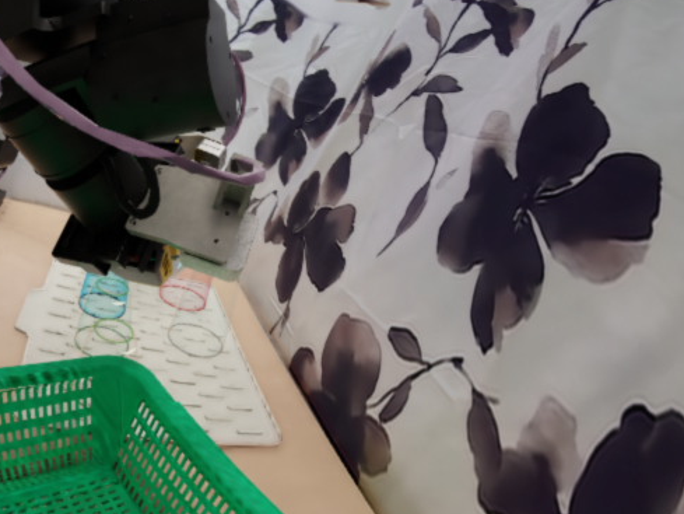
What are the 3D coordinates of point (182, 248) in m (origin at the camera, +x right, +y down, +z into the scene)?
(-0.091, -0.006, 0.220)

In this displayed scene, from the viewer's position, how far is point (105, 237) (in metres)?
0.228

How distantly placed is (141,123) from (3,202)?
80.2 cm

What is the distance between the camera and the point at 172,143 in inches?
10.26

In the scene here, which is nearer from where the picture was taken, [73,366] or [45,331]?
[73,366]

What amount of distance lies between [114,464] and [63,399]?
3.16 inches

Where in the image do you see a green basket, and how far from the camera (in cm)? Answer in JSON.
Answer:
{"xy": [116, 399], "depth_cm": 29.0}

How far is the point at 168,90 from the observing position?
15.0 centimetres

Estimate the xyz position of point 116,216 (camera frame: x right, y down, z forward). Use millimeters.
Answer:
(-136, -27, 219)

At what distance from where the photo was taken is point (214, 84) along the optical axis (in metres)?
0.157

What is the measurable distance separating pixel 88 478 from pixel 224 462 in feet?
0.465

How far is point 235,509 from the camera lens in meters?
0.228

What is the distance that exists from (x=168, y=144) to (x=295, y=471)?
0.354 m

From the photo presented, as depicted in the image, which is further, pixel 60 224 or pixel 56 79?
pixel 60 224

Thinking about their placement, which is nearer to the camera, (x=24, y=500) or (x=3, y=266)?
(x=24, y=500)

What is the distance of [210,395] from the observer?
45.4 centimetres

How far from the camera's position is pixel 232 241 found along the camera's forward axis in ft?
0.764

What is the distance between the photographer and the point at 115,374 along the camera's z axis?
0.289 metres
